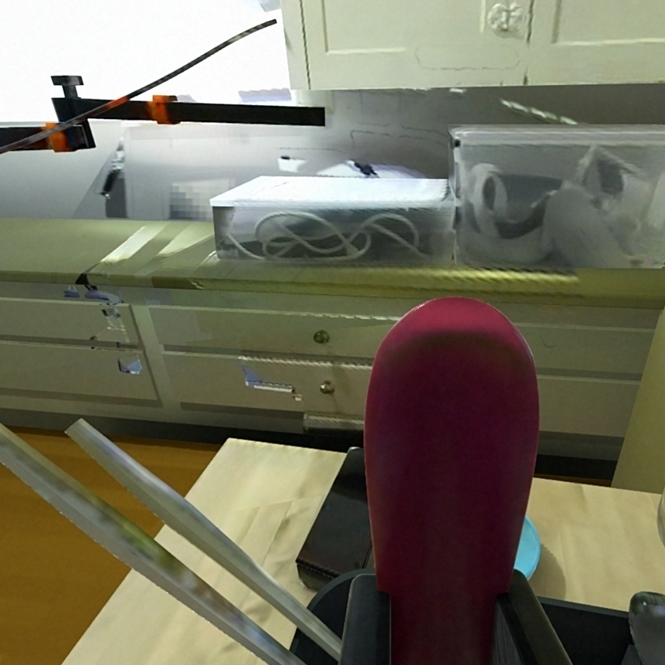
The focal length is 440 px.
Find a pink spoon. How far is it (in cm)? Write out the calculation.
Position in the image: (433, 495)
Edges: (367, 486), (531, 486)
Span in pixels = 531 - 367 = 164 px
Actual span ≈ 2.2 cm
Depth = focal length * actual span / span in pixels = 440 * 2.2 / 164 = 5.9 cm
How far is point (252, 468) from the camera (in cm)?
39.4
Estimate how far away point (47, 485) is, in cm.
10.1
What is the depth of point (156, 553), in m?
0.110
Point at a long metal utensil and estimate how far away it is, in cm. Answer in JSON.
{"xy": [238, 628], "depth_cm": 11.5}
